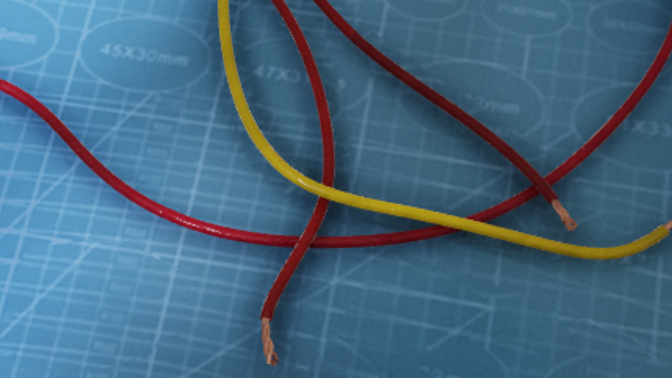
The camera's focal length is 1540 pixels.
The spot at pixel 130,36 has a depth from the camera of 0.531 m.
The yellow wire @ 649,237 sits 0.490 m from the camera.
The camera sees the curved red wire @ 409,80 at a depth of 0.517 m.
